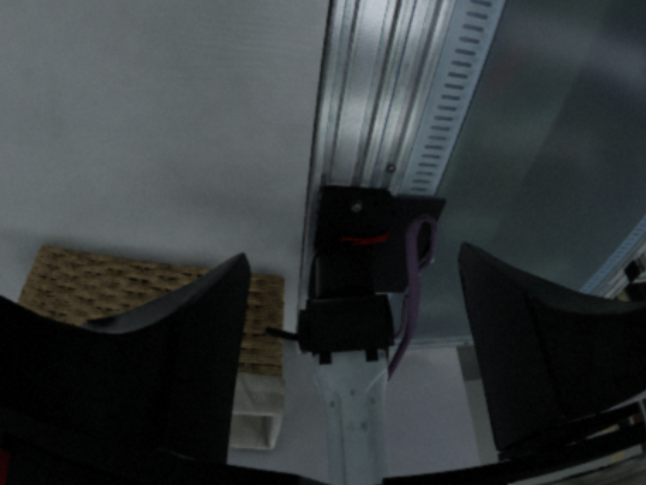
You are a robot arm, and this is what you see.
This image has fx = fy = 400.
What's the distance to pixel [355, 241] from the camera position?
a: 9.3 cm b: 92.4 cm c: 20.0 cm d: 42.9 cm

d

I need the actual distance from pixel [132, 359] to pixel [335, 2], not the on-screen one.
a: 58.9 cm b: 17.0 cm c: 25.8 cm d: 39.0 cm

c

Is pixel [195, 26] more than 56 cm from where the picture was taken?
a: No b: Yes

a

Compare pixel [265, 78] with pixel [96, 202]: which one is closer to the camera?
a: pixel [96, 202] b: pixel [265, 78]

b

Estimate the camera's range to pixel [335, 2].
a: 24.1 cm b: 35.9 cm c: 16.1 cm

a

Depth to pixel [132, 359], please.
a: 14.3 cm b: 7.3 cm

b

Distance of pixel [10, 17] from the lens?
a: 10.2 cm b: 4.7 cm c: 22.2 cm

c

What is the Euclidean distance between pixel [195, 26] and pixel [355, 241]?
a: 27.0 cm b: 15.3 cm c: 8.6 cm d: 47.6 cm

a

